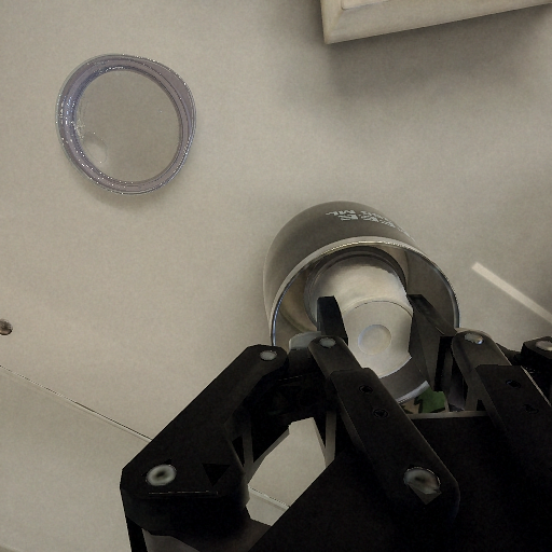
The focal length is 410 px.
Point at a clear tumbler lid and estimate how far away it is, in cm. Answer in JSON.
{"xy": [105, 95], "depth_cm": 24.1}
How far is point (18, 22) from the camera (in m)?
0.237
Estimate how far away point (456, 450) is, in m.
0.085
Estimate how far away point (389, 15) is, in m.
0.202
